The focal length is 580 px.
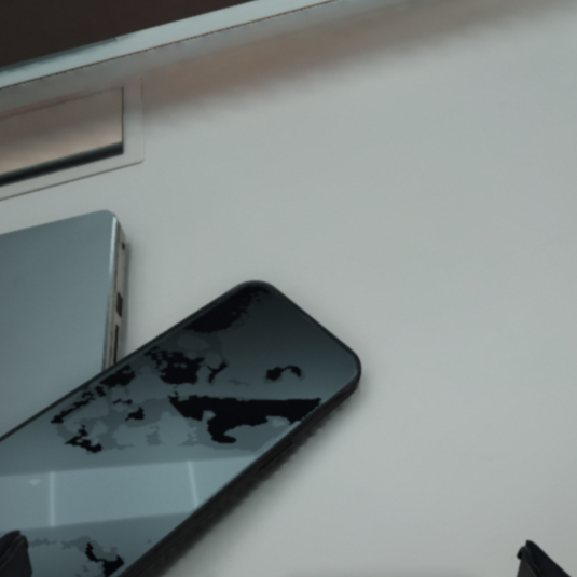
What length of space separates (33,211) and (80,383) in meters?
0.176

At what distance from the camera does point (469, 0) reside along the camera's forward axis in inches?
18.40

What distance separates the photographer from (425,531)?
0.214 metres

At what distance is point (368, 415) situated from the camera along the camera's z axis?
0.823ft

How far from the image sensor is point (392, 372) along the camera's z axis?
26.2 cm

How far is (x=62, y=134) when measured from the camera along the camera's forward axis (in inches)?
17.84

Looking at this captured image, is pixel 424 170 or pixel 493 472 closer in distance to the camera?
pixel 493 472

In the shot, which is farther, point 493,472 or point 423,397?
point 423,397

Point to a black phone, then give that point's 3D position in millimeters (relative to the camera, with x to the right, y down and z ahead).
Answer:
[115,437], at (-68, 60, 237)

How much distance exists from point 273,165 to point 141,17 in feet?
0.660

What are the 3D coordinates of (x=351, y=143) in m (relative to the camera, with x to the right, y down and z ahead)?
(0.042, -0.092, 0.379)

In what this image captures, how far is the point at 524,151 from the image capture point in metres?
0.340

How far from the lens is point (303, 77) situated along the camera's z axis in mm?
442

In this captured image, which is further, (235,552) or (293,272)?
(293,272)

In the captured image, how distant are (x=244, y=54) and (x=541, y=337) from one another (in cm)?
34.1

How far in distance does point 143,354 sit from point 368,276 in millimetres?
118

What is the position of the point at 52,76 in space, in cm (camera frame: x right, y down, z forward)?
(-19.6, -17.7, 52.1)

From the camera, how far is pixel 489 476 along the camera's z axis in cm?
22.2
